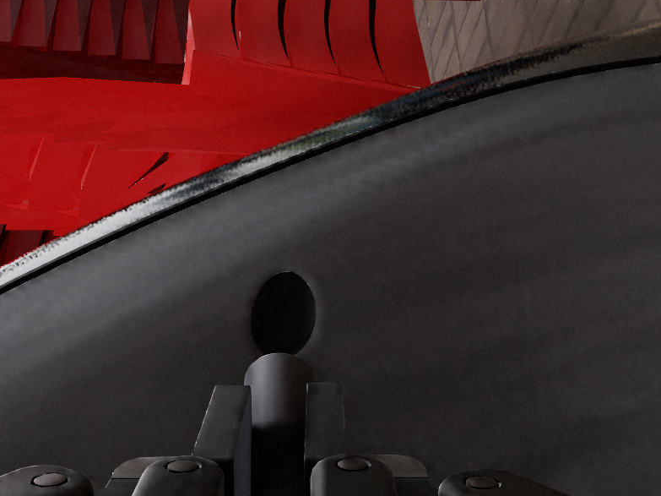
What depth would a depth sensor at the camera report for the surface at (544, 231)? (in centimetres) Answer: 26 cm.
how far away is the surface at (214, 263) from the camera in this shot
(in centimetres) Answer: 26 cm.
Compute the depth of the surface at (40, 298) in camera coordinates. (in centimetres) Answer: 27 cm.
Distance of the surface at (639, 268) from the lens? (in centimetres) Answer: 26 cm.
i need the depth for the surface at (573, 237)
(in centimetres) Answer: 26 cm.
Work out how far the surface at (40, 298) is from the surface at (417, 260). (in centimetres) Answer: 10 cm.
